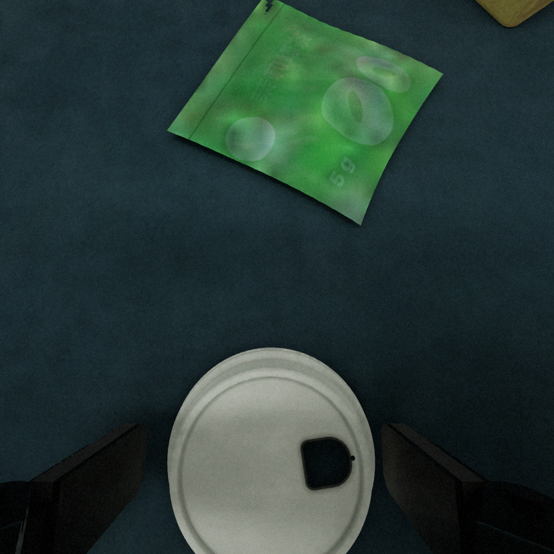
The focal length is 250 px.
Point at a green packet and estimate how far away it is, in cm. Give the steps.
Location: (312, 136)
Endpoints: (218, 59), (396, 146)
Apparent span = sqrt((396 - 218)^2 + (146 - 59)^2) = 198 px
Actual span ≈ 9.3 cm
Depth = focal length * actual span / apparent span = 250 * 9.3 / 198 = 11.7 cm
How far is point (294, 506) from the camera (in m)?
0.08
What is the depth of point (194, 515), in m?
0.08
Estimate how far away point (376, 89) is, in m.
0.11
